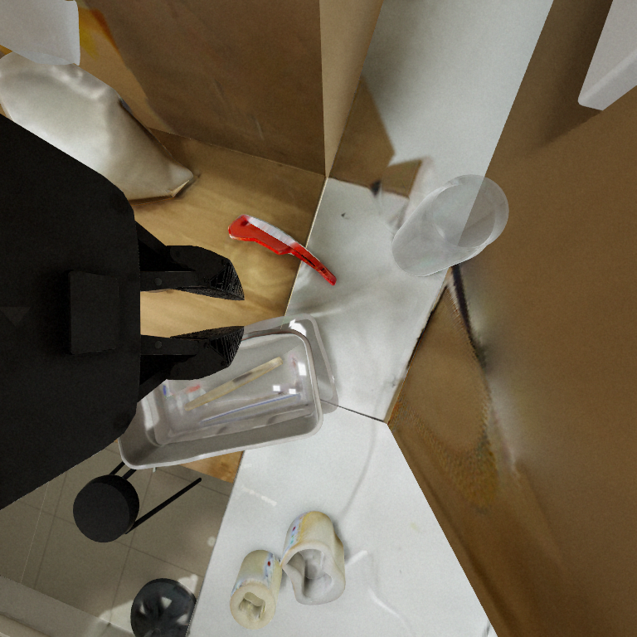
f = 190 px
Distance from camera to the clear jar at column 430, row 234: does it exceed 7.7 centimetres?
yes
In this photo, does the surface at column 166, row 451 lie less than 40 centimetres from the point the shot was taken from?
yes
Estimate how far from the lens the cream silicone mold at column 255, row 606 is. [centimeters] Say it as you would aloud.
twenty-seven centimetres
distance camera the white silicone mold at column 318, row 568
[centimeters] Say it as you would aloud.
twenty-seven centimetres
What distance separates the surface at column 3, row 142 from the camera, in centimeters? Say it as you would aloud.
four centimetres
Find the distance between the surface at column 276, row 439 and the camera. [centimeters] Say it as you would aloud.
twenty-two centimetres
